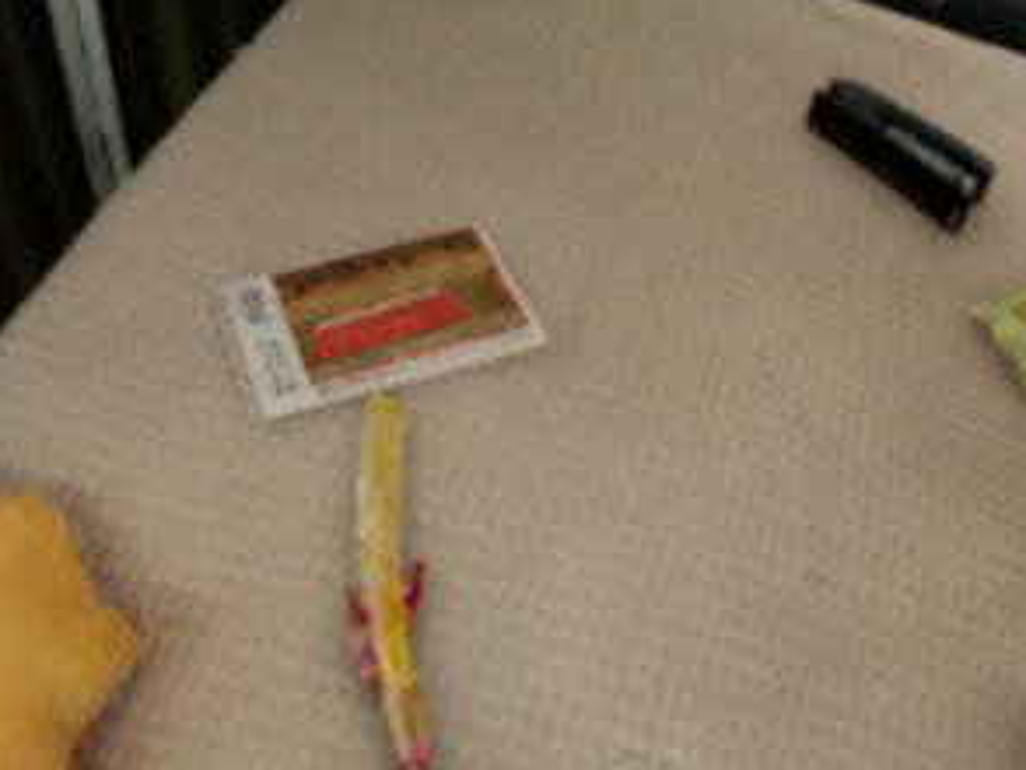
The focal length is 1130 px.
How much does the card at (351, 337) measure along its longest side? 0.138m
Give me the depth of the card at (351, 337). 0.533m
